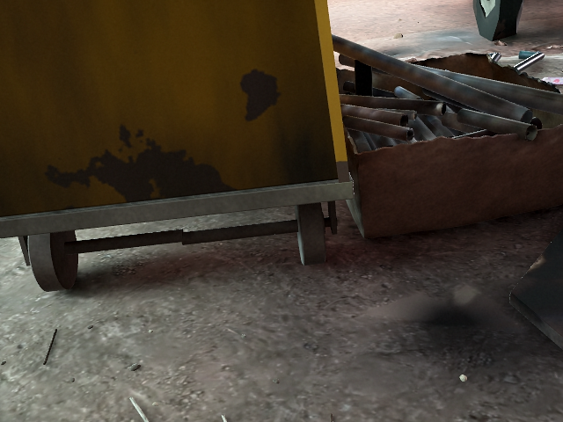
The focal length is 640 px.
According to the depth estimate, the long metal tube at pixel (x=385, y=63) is 980 mm from the camera.
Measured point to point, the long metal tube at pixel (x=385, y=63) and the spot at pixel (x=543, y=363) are 539 mm apart.
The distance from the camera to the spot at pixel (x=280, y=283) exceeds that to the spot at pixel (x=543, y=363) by 160 mm.
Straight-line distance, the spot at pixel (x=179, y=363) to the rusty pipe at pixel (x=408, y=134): 416 mm.
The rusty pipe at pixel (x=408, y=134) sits 833 mm from the camera.
